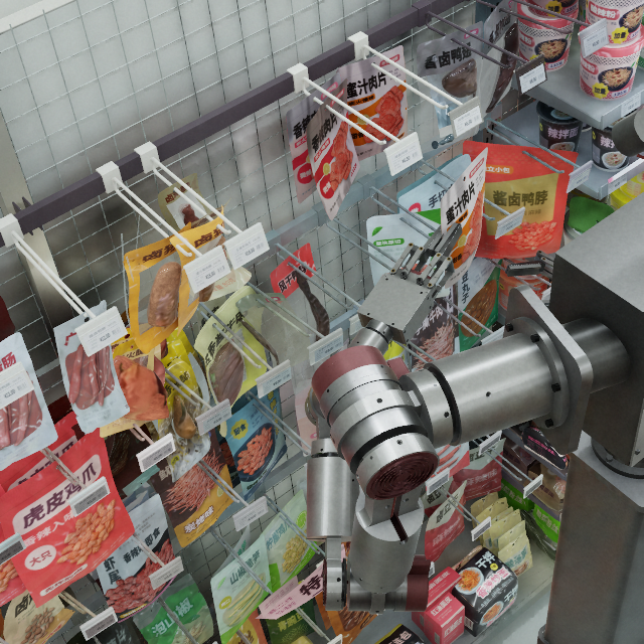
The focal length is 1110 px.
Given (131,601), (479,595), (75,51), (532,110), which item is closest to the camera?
(75,51)

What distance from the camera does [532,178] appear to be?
211.6 centimetres

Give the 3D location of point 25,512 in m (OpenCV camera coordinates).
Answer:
(-0.447, 0.288, 1.671)

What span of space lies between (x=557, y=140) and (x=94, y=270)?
91.1 centimetres

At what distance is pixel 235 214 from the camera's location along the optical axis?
76.25 inches

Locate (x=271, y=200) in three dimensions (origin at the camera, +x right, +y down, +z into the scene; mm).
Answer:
(-91, -216, 1975)

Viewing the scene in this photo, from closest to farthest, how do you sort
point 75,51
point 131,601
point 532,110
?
point 75,51 < point 131,601 < point 532,110

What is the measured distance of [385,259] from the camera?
2040 mm

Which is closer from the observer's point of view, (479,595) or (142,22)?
(142,22)

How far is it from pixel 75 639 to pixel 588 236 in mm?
1363

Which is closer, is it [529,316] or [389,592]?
[529,316]

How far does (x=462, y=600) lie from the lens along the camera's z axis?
2.789 metres

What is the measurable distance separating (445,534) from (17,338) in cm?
160.9

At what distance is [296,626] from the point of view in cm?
268.9

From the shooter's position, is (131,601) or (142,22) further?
(131,601)

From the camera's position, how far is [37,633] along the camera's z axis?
1979 mm

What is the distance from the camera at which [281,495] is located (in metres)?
2.549

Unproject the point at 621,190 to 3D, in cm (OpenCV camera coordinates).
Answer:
(61.8, -27.1, 228.5)

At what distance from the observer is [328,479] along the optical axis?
1.482 meters

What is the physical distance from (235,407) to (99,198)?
57.1cm

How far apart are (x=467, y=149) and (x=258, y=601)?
1.070 metres

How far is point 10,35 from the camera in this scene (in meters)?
1.469

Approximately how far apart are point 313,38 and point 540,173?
1.792 ft
